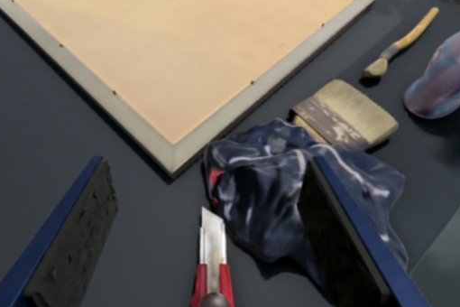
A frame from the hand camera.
For the fingers to line up with the wide brush at (327, 113), the hand should shift twelve centimetres right.
Along the gripper's pointing direction, the small thin paintbrush at (380, 68) lies ahead of the fingertips by twenty-one centimetres.
Depth-wise, along the approach, the light brown backing board at (146, 4) lies in front of the fingers by thirty-four centimetres.
The left-right offset of the small thin paintbrush at (380, 68) with respect to the end effector is nineteen centimetres right.
The left/right displacement of the light brown backing board at (146, 4) relative to the tool tip is nine centimetres left.
For alignment with the spot at pixel (184, 112), the direction of travel is left.
